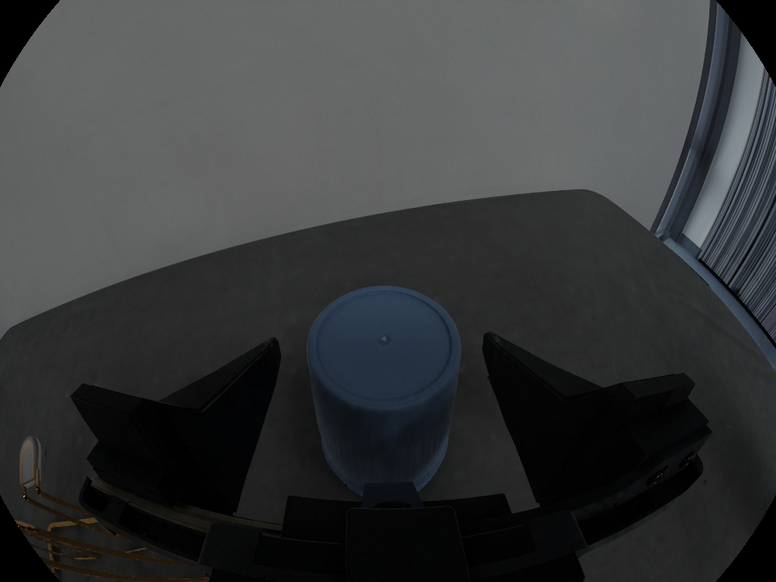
> Distance of pixel (518, 320) from the gripper fingertips? (in cm)
23 centimetres
> Along the gripper's pointing direction, would pixel (243, 42) lie beyond a 10 centimetres advance?
Yes
> For a straight-on approach to pixel (243, 42), what lateral and vertical repositioning does the gripper need first? (in cm)
15 centimetres left, then 24 centimetres up
> left or right to line up w/ pixel (536, 246)?
Right
> Advance the TCP 20 centimetres along its approach direction: would it remain short of pixel (536, 246)?
Yes
